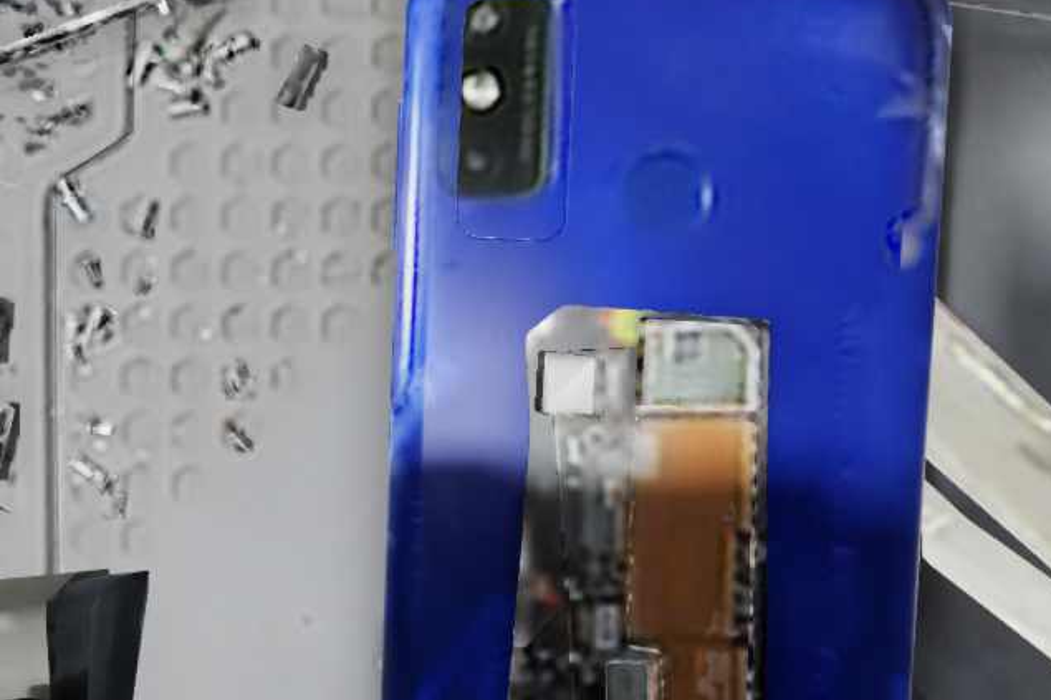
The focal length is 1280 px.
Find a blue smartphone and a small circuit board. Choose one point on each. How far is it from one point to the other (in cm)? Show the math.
Blue smartphone: pixel (560, 62), depth ≈ 17.4 cm
Small circuit board: pixel (588, 687), depth ≈ 17.8 cm
Difference across the image ≈ 8.6 cm
Depth difference = 17.8 − 17.4 = 0.4 cm
Distance = √(difference across the image² + depth difference²) = √(8.6² + 0.4²) = 8.6 cm
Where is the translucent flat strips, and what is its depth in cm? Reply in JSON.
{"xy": [975, 414], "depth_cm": 18.7}
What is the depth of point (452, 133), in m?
0.18
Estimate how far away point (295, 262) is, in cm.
19.3
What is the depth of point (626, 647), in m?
0.18
